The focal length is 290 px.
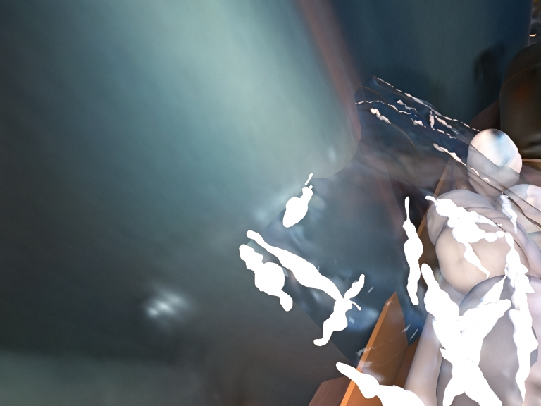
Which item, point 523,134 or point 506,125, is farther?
point 506,125

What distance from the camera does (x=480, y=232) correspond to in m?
0.12

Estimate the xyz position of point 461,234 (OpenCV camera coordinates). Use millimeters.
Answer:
(79, 13, 120)

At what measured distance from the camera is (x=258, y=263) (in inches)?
3.31

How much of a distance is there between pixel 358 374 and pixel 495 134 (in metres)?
0.19

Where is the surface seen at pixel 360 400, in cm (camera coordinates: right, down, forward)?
(5.1, 11.1, 16.4)

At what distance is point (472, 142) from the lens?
20.6 centimetres

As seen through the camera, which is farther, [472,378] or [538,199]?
[538,199]

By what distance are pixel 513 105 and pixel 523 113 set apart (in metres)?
0.02

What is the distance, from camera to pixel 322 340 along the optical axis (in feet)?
0.26

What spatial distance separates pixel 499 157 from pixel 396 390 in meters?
0.18

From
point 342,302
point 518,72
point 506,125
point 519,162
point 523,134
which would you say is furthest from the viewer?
point 518,72

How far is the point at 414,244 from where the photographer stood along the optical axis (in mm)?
106

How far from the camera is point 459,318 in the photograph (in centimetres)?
9.6

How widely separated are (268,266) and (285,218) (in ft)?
0.08

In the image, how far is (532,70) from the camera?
0.913ft

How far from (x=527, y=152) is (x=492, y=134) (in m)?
0.08

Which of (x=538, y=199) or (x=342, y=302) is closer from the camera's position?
(x=342, y=302)

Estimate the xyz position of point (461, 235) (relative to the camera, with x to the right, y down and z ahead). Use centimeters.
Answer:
(7.8, 1.3, 12.0)

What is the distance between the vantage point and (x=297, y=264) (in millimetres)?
89

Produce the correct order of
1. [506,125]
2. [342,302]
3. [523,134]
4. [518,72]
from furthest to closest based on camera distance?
[518,72]
[506,125]
[523,134]
[342,302]

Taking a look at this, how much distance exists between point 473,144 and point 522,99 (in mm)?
119

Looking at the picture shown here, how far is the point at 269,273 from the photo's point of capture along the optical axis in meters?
0.08
